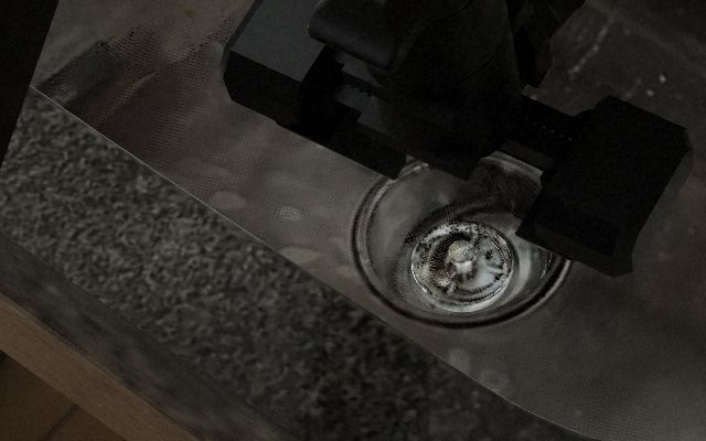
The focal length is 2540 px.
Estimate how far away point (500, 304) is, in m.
1.095
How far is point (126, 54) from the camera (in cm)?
114.7
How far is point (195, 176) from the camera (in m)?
1.111
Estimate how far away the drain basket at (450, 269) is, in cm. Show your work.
Actual size ~ 4.5 cm
Opposite edges: (410, 266), (513, 266)
Size in the image = 513 - 410 = 103 px
Distance from the camera = focal length * actual size / size in the image = 2540 * 4.5 / 103 = 111.0 cm
